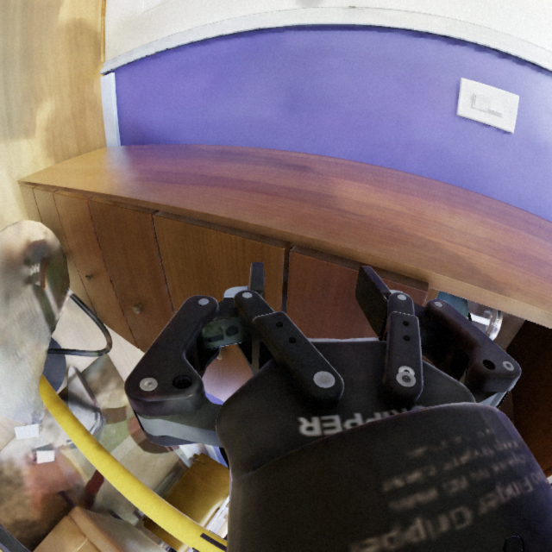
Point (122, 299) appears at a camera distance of 18.8 inches.
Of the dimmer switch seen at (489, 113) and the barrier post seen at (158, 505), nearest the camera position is the dimmer switch.
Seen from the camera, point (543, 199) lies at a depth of 15.0 inches.
